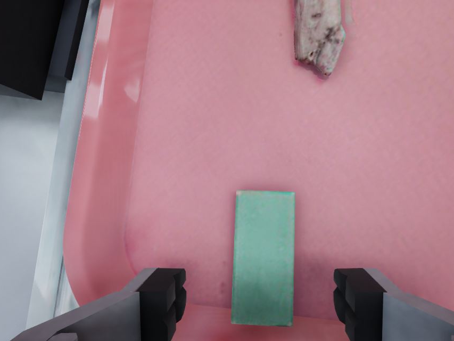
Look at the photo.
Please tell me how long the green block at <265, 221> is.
Roughly 62 mm.
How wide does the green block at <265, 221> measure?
Roughly 29 mm.
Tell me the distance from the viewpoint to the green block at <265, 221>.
Roughly 101 mm.
